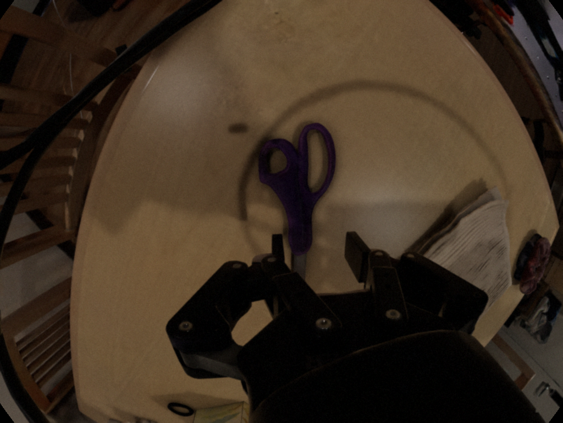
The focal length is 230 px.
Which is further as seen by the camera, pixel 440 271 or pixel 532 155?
pixel 532 155

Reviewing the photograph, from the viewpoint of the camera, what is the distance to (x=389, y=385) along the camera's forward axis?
29 mm

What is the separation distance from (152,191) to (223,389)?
1.009 feet

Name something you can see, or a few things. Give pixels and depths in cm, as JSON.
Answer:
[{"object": "purple scissors", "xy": [297, 164], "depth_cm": 19.5}, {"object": "chair", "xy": [36, 312], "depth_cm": 28.6}]

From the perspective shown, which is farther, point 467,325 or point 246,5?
point 246,5

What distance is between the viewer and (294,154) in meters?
0.192

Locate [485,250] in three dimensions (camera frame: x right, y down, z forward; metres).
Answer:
(0.272, 0.052, 0.226)

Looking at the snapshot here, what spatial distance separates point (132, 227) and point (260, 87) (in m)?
0.187

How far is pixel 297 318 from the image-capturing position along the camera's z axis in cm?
7.7

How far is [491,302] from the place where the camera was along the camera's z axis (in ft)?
0.831

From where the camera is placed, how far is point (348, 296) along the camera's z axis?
9.4 cm

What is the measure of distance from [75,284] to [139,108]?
256 mm

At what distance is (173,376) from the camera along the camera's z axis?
0.274 meters

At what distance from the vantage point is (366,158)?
0.205 metres

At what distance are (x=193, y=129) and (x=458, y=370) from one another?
8.75 inches

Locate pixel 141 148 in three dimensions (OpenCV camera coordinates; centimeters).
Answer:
(-13.4, -6.0, 19.2)

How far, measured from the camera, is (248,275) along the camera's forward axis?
0.118 metres

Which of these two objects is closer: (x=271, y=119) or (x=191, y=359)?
(x=191, y=359)
